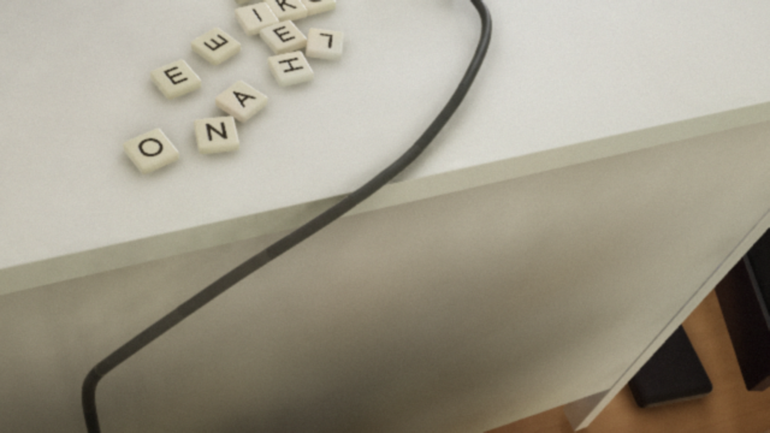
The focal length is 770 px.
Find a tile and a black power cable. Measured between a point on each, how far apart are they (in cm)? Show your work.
Tile: at (231, 101), depth ≈ 38.0 cm
Black power cable: at (450, 106), depth ≈ 39.1 cm
Gap in the image plane ≈ 10.9 cm
Depth gap = 39.1 - 38.0 = 1.1 cm
Straight-line distance = √(gap in the image plane² + depth gap²) = √(10.9² + 1.1²) = 11.0 cm
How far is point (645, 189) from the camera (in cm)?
49.7
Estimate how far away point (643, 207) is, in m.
0.518
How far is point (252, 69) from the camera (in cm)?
40.3
